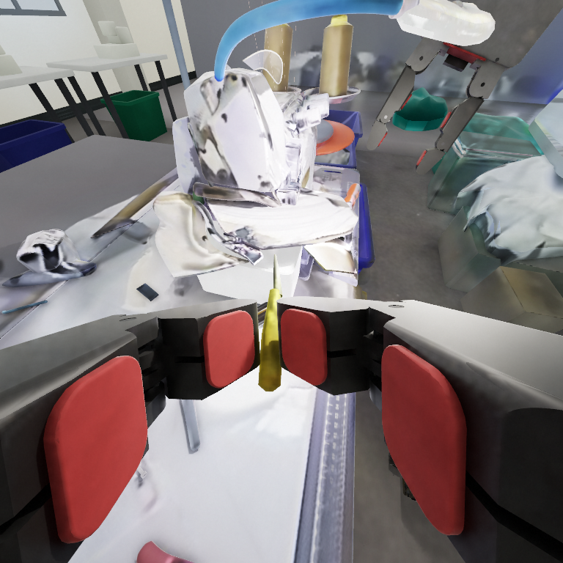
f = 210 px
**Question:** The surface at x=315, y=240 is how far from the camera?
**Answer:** about 0.270 m

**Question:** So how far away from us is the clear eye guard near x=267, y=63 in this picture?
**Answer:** about 0.221 m

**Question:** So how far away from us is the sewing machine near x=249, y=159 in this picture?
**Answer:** about 0.253 m

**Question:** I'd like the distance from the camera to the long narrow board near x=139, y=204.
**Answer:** about 0.538 m

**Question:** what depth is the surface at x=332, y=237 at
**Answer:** about 0.276 m

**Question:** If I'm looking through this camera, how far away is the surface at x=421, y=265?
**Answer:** about 1.473 m

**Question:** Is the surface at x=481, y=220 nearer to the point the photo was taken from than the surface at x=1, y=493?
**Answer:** nope

